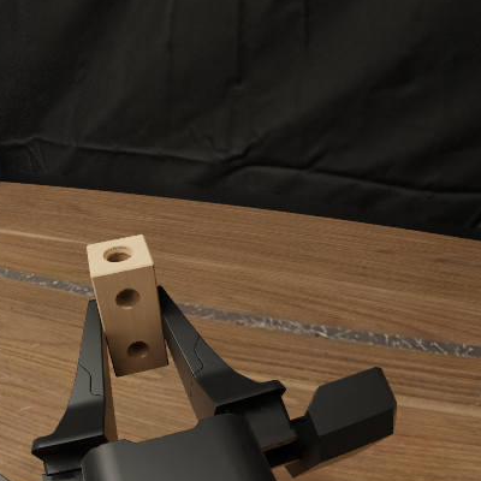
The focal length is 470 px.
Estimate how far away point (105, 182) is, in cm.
83.5
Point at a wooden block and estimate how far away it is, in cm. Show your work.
Pixel: (142, 336)
Endpoints: (98, 312), (158, 298)
Size in pixels = √((158 - 98)² + (312 - 298)²) = 62 px
Physical size ≈ 2.6 cm
Depth = focal length · physical size / size in pixels = 470 · 2.6 / 62 = 19.7 cm
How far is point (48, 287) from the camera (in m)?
0.559
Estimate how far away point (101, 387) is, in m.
0.178
